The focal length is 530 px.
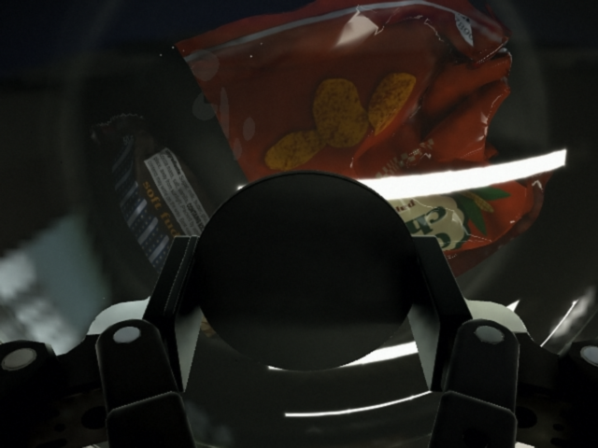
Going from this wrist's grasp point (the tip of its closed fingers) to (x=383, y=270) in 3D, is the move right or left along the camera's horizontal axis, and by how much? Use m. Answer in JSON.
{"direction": "right", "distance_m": 0.020}

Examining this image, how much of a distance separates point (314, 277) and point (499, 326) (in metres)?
0.046

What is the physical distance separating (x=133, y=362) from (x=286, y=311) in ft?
0.161

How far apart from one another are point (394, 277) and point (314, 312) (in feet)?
0.074

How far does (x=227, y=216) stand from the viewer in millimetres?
127

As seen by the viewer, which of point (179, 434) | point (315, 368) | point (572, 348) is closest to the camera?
point (179, 434)

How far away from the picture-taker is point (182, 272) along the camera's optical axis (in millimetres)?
125

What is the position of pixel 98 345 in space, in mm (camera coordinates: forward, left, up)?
(101, 38, -23)

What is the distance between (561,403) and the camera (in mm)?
97

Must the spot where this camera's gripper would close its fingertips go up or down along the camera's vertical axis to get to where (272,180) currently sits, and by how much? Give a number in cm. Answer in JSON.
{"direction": "up", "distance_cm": 1.9}

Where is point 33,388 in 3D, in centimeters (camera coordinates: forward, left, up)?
(9.3, 4.7, -2.9)

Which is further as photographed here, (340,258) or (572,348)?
(340,258)

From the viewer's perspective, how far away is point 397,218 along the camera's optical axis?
0.128 meters

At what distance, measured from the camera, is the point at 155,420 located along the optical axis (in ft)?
0.262

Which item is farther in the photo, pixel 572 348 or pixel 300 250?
pixel 300 250

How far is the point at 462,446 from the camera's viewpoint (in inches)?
2.99

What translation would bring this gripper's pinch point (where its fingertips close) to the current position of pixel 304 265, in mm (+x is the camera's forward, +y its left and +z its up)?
(-20, 0, -1)

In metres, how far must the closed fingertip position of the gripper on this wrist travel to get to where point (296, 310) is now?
0.020

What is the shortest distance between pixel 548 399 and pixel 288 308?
63 mm

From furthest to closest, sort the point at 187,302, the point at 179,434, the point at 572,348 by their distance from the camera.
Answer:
the point at 187,302 → the point at 572,348 → the point at 179,434

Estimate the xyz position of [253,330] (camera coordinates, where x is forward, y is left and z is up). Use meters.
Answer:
(0.140, 0.012, -0.028)

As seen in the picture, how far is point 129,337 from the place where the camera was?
3.99 inches

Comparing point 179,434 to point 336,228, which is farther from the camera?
point 336,228

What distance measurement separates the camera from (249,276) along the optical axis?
5.23 inches

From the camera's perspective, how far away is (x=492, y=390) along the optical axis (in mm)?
90

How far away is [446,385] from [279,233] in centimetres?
5.4
